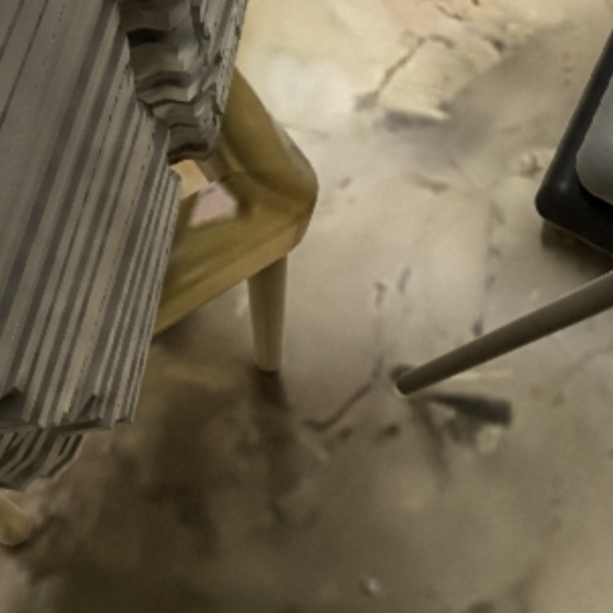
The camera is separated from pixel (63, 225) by 0.228 m.
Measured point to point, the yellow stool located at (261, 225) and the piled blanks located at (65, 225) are 0.198 m apart.
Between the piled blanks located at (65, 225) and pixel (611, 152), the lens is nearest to the piled blanks located at (65, 225).
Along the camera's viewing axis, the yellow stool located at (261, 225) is 0.419 m out.
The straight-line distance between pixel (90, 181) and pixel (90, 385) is 0.091 m.
